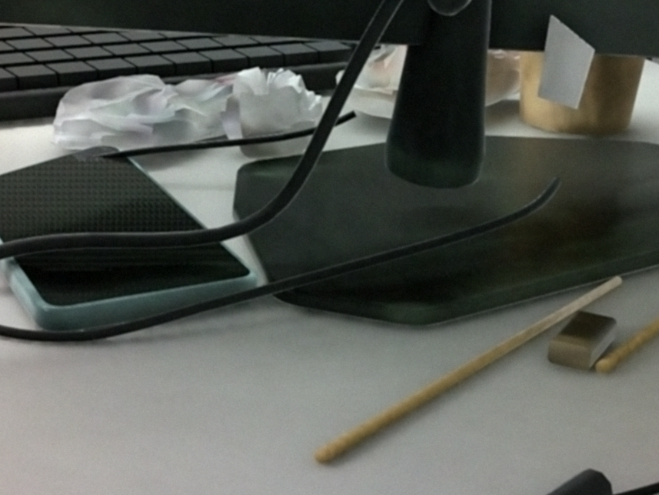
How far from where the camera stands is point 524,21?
730mm

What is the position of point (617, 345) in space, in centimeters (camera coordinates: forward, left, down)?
(64.8, -9.5, 3.2)

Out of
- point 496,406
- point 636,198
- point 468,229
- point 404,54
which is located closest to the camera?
point 496,406

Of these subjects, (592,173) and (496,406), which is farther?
(592,173)

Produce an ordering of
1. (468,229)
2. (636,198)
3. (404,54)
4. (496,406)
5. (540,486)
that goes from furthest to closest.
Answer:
(404,54), (636,198), (468,229), (496,406), (540,486)

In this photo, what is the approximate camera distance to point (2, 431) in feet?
1.81

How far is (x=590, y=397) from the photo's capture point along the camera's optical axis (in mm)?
606

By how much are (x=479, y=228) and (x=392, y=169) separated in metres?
0.04

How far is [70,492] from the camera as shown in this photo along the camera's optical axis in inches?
20.54

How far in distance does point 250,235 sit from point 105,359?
112 mm

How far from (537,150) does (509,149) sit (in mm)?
12

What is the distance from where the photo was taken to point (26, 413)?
1.855ft

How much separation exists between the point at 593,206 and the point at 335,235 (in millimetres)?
114

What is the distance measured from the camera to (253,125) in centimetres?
78.1

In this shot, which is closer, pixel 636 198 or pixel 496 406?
pixel 496 406

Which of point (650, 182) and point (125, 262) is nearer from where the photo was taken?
point (125, 262)

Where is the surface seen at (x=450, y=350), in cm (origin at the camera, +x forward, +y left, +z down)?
(63.3, -3.9, 3.3)

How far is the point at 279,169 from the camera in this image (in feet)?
2.56

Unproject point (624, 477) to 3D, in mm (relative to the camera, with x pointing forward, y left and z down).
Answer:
(555, -83, 64)

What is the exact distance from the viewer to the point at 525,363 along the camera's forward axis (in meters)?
0.63

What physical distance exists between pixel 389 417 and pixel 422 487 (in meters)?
0.04

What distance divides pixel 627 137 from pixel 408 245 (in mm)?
213

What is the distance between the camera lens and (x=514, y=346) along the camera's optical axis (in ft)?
2.09
